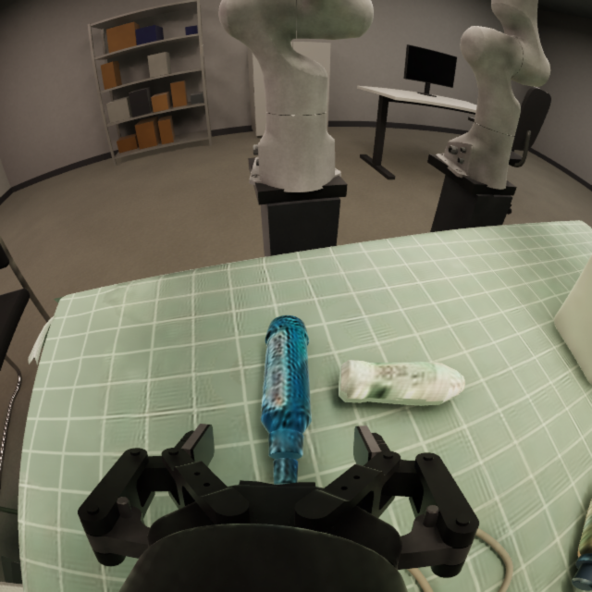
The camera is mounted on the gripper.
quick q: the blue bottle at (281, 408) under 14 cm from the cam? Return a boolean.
False
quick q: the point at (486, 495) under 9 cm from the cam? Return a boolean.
False
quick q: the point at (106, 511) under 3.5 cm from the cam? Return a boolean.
False
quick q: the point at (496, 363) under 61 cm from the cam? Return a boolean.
True
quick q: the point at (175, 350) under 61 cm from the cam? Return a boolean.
True
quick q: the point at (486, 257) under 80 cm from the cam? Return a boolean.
True
